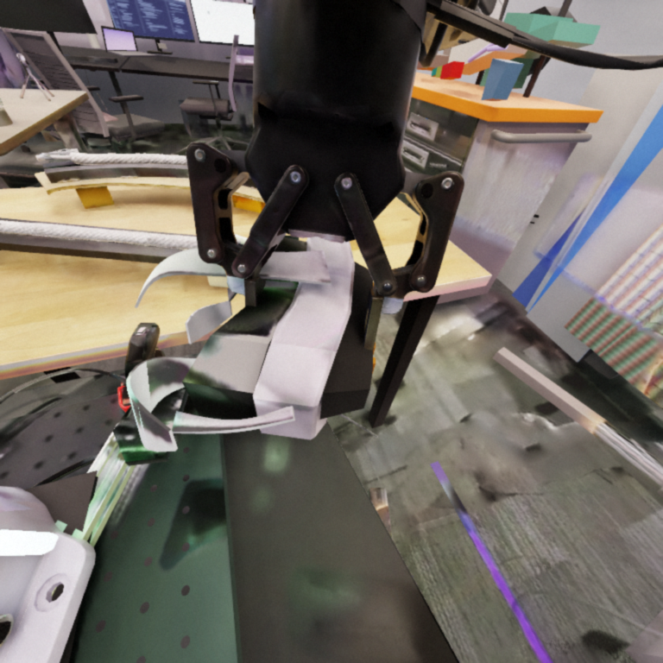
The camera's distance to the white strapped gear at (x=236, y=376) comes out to 15.4 cm.
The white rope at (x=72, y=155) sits 57.3 cm from the camera.
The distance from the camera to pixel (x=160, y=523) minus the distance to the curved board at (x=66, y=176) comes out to -35.1 cm.
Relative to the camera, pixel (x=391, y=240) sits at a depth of 61.1 cm.
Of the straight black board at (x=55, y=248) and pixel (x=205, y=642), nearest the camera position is pixel (x=205, y=642).
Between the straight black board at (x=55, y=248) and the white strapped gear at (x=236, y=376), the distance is 46.3 cm.
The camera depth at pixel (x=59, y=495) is 20.2 cm.
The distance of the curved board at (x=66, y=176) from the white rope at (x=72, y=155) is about 4.5 cm.
